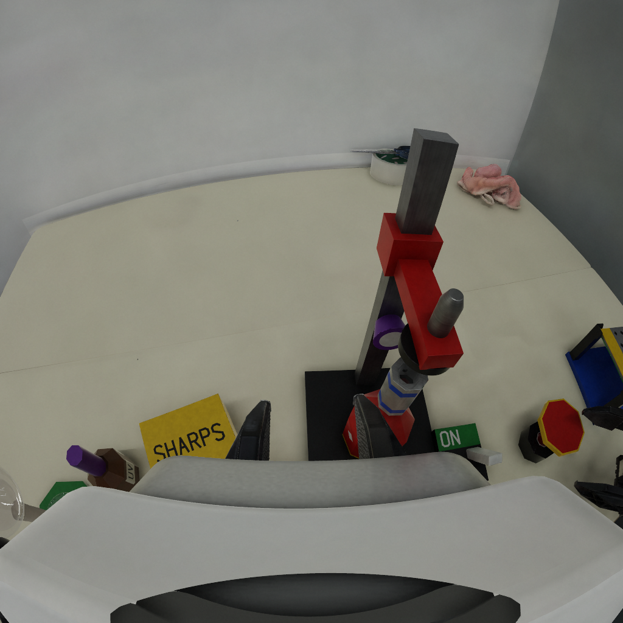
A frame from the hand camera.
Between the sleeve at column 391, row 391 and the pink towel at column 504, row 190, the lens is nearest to the sleeve.
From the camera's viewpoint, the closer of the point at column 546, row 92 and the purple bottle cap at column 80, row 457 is the purple bottle cap at column 80, row 457.
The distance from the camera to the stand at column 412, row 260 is 7 inches.
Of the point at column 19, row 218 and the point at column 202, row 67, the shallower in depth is the point at column 202, row 67.
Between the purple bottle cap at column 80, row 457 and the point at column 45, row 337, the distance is 11 inches.
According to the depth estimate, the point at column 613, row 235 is 19 inches from the camera.
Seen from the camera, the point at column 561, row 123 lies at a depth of 21 inches.
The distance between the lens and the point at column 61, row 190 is 20 inches.
